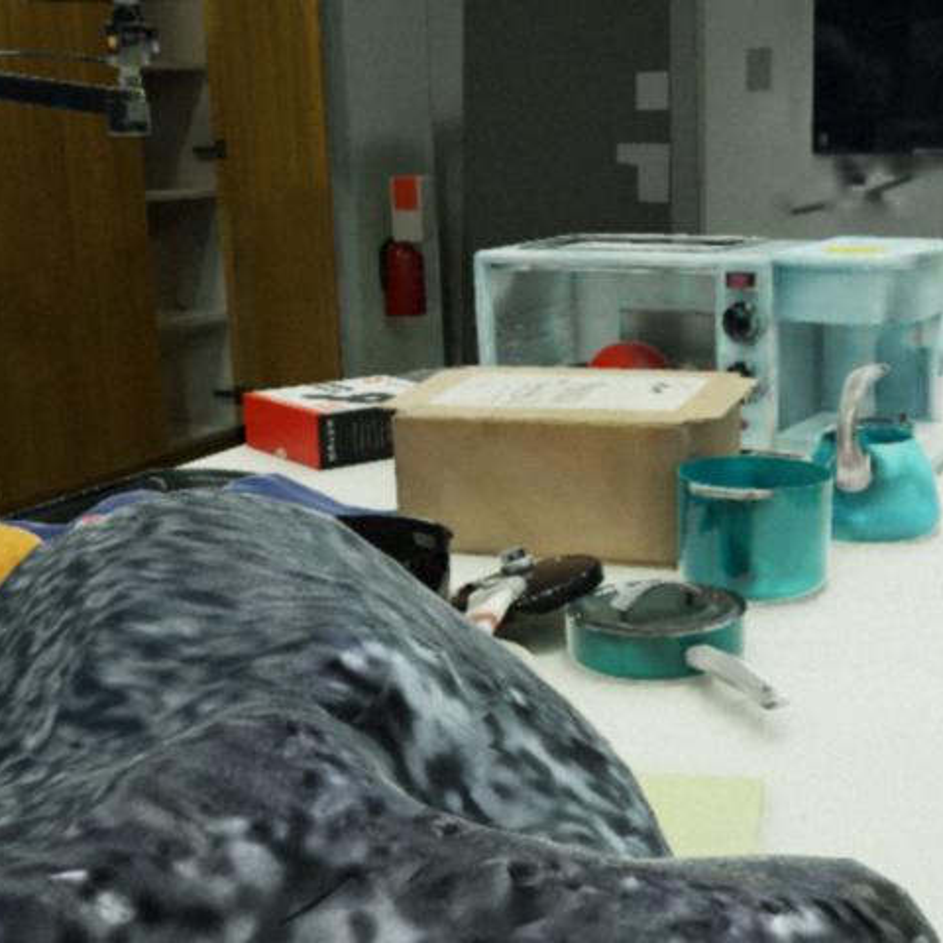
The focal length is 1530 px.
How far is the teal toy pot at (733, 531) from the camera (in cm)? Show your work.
Physical size ≈ 10.6 cm
Opposite edges: (678, 526), (831, 526)
Size in the image = 831 − 678 = 153 px
Depth = focal length × physical size / size in the image = 1530 × 10.6 / 153 = 106.0 cm
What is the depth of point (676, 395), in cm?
117.7
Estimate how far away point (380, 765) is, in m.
0.436
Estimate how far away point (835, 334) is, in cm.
146.8
